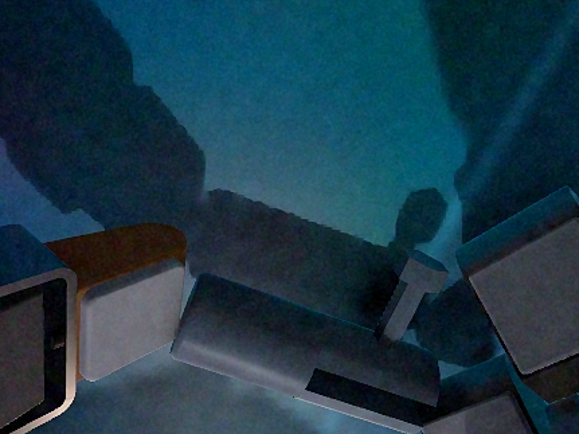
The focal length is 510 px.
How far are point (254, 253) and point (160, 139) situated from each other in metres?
0.040

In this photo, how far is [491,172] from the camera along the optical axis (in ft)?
0.420

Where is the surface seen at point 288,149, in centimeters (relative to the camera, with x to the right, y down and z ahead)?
(0.0, -1.7, 12.5)

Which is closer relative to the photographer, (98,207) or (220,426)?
(98,207)

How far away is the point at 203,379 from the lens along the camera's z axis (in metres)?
0.162

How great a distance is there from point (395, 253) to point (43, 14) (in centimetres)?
10.4

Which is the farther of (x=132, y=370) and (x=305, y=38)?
(x=132, y=370)

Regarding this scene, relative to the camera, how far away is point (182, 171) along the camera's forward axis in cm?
12.8

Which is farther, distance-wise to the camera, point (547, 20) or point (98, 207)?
point (98, 207)

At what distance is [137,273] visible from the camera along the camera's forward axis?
108 millimetres

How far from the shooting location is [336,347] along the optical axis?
0.413 ft

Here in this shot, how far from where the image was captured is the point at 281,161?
0.416ft

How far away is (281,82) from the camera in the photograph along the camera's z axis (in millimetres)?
117

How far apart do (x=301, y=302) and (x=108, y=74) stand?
0.080m

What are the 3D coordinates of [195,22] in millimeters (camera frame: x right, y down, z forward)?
(-21, -44, 111)

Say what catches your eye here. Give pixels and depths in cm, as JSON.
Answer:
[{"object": "slotted grey cylinder", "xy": [325, 343], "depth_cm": 12.5}]

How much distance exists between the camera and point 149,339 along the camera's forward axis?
0.117 meters

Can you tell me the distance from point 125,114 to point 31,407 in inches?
2.59
